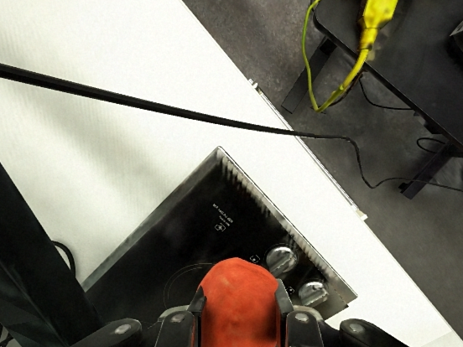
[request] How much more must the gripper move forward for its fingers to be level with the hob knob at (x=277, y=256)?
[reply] Estimated 14.7 cm.
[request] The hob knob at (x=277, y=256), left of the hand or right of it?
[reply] It's right for the hob knob at (x=277, y=256).
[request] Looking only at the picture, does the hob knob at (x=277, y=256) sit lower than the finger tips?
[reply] No.
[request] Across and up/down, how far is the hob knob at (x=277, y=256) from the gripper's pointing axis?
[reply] You'd move 4.6 cm to the right and 2.2 cm down.
